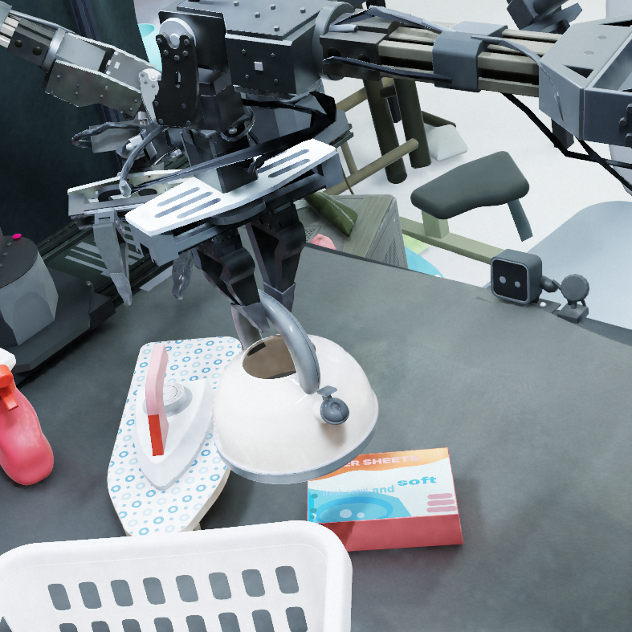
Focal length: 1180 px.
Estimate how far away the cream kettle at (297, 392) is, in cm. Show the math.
Real size ≈ 11.9 cm
Edge pixels: (220, 378), (378, 408)
Size in the image = √((378 - 220)² + (408 - 378)²) = 161 px
Depth = focal length · real size / size in the image = 1180 · 11.9 / 161 = 87.2 cm
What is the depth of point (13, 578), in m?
0.875
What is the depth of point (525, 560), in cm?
91.0
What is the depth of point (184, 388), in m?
1.104
